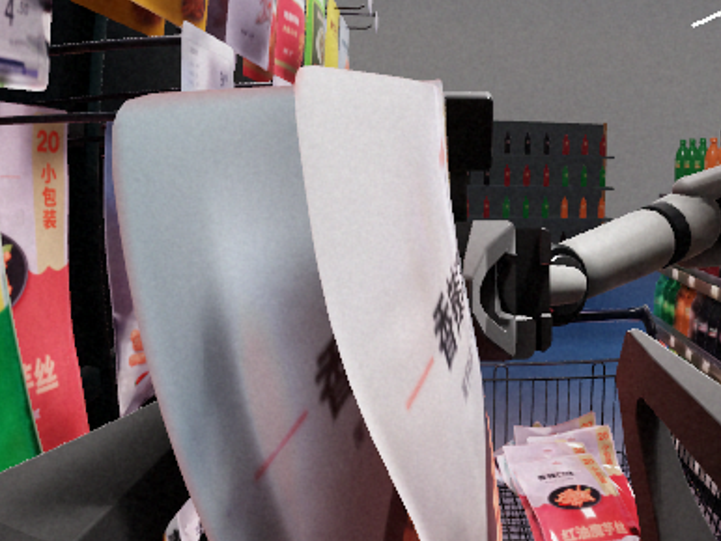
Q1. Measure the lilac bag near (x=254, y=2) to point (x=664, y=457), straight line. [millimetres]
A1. 584mm.

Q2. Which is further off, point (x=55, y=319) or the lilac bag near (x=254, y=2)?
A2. The lilac bag near (x=254, y=2).

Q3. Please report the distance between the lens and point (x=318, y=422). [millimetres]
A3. 92mm.

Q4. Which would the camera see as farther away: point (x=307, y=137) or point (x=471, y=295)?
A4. Point (x=471, y=295).

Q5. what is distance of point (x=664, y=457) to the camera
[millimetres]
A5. 92mm.

